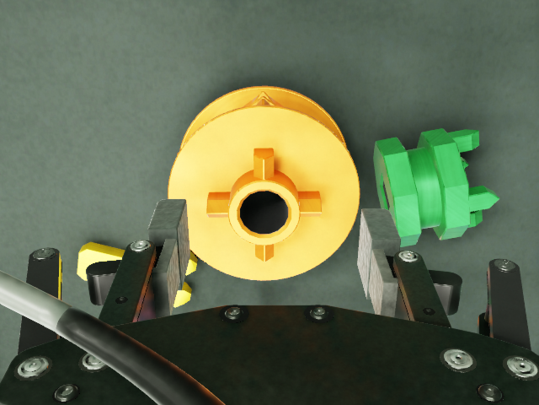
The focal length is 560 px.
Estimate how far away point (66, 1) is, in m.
0.18
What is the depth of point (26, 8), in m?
0.18
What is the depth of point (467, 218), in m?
0.18
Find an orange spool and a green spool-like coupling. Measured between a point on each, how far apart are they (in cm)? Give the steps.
Orange spool: pixel (242, 218), depth ≈ 17.1 cm
Green spool-like coupling: pixel (411, 191), depth ≈ 17.7 cm
Difference across the image ≈ 5.4 cm
Depth difference = 17.7 - 17.1 = 0.6 cm
Straight-line distance = sqrt(difference across the image^2 + depth difference^2) = sqrt(5.4^2 + 0.6^2) = 5.4 cm
